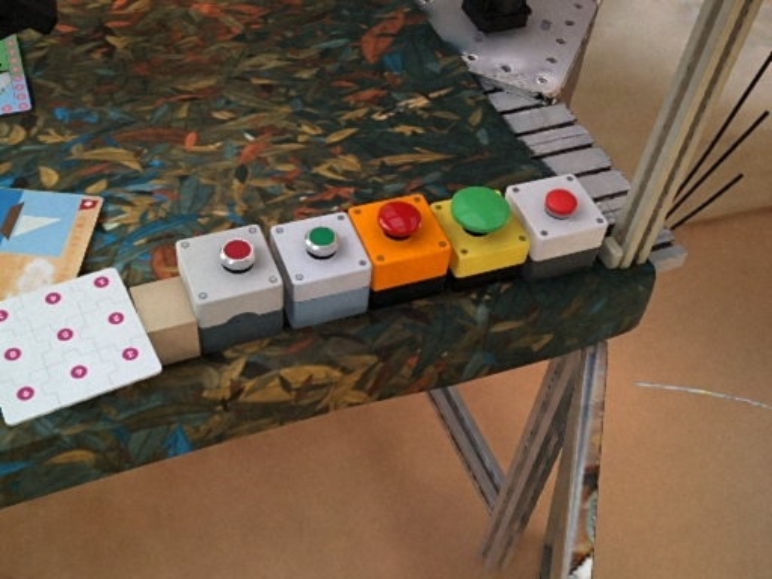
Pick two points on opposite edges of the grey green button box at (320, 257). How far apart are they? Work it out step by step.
Real size ≈ 9.3 cm
Endpoints: (312, 218), (335, 319)
Size in pixels = sqrt((335 - 312)^2 + (319 - 218)^2) = 104 px
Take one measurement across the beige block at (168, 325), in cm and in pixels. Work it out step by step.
Real size ≈ 7.0 cm
Endpoints: (154, 282), (180, 360)
Size in pixels = sqrt((180 - 154)^2 + (360 - 282)^2) = 82 px
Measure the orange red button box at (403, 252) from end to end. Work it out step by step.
Real size ≈ 9.9 cm
Endpoints: (392, 199), (414, 300)
Size in pixels = sqrt((414 - 392)^2 + (300 - 199)^2) = 103 px
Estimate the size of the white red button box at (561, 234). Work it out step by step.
Real size ≈ 9.4 cm
Endpoints: (549, 178), (570, 272)
Size in pixels = sqrt((570 - 549)^2 + (272 - 178)^2) = 96 px
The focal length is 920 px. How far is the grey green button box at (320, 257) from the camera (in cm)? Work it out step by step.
Distance from the camera = focal length * real size / size in pixels = 920 * 9.3 / 104 = 82.3 cm
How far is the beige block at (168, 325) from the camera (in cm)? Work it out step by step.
Distance from the camera = focal length * real size / size in pixels = 920 * 7.0 / 82 = 78.5 cm
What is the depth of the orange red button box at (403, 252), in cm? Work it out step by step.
Distance from the camera = focal length * real size / size in pixels = 920 * 9.9 / 103 = 88.4 cm
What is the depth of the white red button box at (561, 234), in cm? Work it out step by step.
Distance from the camera = focal length * real size / size in pixels = 920 * 9.4 / 96 = 90.1 cm
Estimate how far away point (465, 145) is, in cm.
101.1
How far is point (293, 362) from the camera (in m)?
0.801
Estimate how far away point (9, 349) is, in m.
0.720
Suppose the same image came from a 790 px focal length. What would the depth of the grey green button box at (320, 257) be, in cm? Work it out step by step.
Distance from the camera = focal length * real size / size in pixels = 790 * 9.3 / 104 = 70.6 cm
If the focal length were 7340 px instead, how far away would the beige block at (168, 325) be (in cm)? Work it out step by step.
Distance from the camera = focal length * real size / size in pixels = 7340 * 7.0 / 82 = 626.6 cm
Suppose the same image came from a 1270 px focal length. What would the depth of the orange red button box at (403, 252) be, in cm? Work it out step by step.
Distance from the camera = focal length * real size / size in pixels = 1270 * 9.9 / 103 = 122.1 cm
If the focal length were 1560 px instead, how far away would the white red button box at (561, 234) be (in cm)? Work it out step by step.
Distance from the camera = focal length * real size / size in pixels = 1560 * 9.4 / 96 = 152.8 cm
